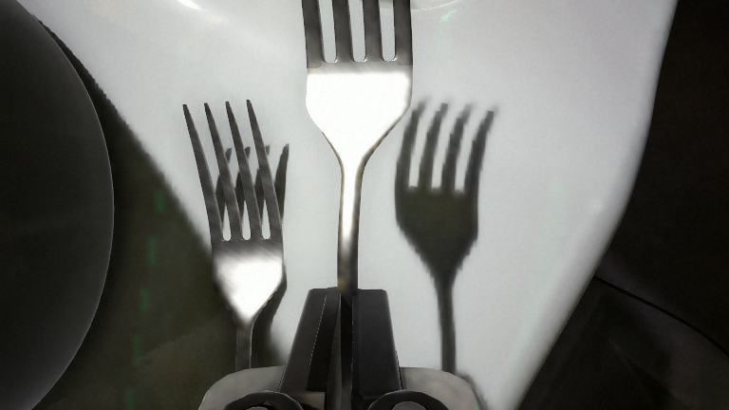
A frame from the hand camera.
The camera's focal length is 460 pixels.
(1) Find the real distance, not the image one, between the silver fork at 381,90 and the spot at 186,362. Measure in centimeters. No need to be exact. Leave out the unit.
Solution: 11
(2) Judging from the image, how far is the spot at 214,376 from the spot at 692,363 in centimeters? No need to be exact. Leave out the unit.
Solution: 120
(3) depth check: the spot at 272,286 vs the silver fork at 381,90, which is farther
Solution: spot at 272,286
